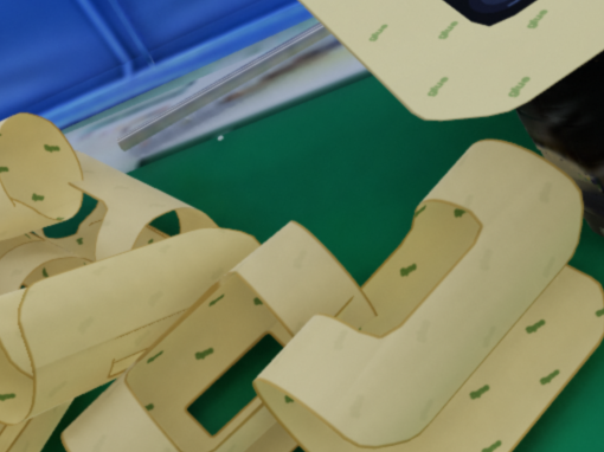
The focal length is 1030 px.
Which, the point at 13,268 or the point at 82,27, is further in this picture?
the point at 82,27

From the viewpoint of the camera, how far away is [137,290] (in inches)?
11.88

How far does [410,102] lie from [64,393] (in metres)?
0.136

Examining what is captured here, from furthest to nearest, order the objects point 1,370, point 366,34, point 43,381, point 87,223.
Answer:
point 87,223
point 1,370
point 43,381
point 366,34

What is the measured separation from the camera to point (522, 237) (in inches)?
10.35

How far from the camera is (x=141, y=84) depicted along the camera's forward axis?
478 millimetres

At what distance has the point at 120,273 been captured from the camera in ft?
0.994

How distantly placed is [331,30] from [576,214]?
82 millimetres

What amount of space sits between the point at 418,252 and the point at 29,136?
0.530 feet

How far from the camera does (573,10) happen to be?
0.208 metres

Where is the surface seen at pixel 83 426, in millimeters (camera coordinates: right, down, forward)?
(-61, 56, 287)

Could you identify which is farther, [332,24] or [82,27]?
[82,27]

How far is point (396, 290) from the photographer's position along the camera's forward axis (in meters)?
0.301

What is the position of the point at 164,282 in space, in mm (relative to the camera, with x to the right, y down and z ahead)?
(-41, 17, 309)

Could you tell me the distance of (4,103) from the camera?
500mm

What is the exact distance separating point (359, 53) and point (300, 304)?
84mm

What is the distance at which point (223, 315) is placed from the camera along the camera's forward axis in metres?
0.322
